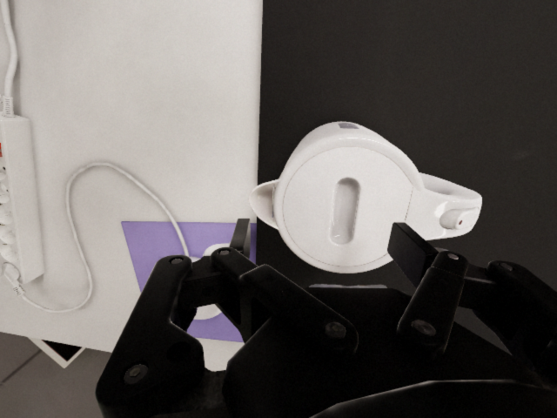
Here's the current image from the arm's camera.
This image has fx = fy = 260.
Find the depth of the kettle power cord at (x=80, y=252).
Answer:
about 49.8 cm
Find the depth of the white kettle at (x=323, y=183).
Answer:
about 20.1 cm
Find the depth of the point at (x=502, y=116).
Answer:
about 30.5 cm
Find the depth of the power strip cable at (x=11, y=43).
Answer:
about 37.6 cm
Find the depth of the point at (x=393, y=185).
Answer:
about 19.5 cm
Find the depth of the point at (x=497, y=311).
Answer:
about 10.9 cm
